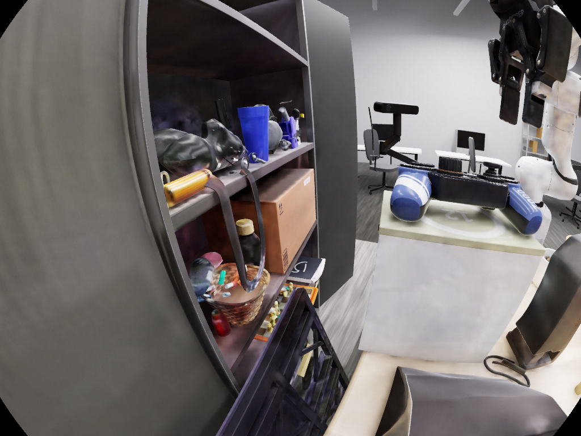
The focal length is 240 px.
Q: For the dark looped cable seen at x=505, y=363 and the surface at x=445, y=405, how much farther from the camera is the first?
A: roughly 7.9 centimeters
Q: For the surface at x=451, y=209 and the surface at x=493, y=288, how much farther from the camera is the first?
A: roughly 6.0 centimeters
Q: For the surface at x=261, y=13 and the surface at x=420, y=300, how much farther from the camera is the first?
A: roughly 66.8 centimeters
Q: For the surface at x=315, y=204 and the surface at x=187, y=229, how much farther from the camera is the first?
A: roughly 26.6 centimeters
